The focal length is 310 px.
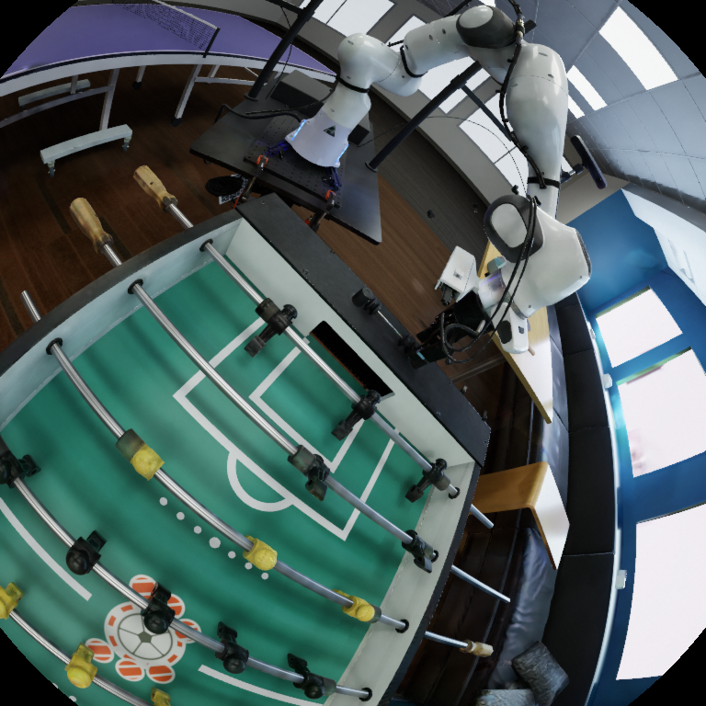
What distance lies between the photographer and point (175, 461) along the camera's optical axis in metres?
0.38

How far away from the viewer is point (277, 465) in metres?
0.47

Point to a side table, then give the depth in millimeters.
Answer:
(545,504), 1190 millimeters

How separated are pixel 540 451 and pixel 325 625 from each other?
6.261 ft

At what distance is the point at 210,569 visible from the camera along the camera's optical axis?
0.34m

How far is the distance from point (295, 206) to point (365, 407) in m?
1.86

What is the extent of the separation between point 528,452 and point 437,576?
1.75 metres

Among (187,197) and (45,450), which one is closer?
(45,450)

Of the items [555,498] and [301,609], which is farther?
[555,498]

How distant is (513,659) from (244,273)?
2014 millimetres

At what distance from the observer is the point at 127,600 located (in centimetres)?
24.0

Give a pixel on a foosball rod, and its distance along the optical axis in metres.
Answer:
(362, 410), 0.518 metres

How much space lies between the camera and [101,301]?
0.31 meters

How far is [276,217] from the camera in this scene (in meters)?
0.54

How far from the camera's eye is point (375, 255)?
7.492 feet

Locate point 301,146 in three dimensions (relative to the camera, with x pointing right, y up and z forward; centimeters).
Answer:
(-14.4, 57.2, 71.3)

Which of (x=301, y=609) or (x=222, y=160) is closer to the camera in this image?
(x=301, y=609)

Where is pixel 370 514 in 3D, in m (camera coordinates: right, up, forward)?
(0.027, -0.256, 0.443)

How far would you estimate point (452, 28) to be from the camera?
1.128 ft
